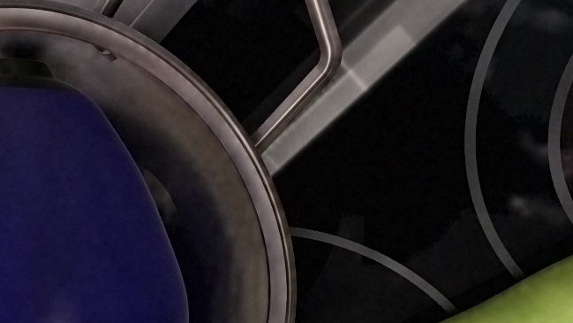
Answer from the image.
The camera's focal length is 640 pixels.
<question>What depth would a depth sensor at the camera report for the spot at [28, 17] in centimeters?</question>
<answer>around 10.4 cm</answer>
<question>Kindly provide the distance between the spot at [50, 22] and the spot at [424, 293]. (in centimeters)</question>
<answer>around 8.8 cm</answer>
<question>Work out how far the spot at [81, 282] is from the spot at [28, 17]. (in centimeters)</question>
<answer>around 4.4 cm</answer>
<question>i need the depth for the spot at [453, 26]
(in centimeters)</question>
<answer>around 12.0 cm</answer>
<question>How far is the spot at [390, 39] located from the spot at [494, 154] in centimeters?</question>
<answer>around 3.0 cm</answer>
<question>Which of these two is further from the camera: the spot at [424, 293], the spot at [50, 22]?</question>
<answer>the spot at [424, 293]</answer>
<question>Under 20 cm from the camera, the spot at [81, 282]? (yes/no)</question>
<answer>yes</answer>
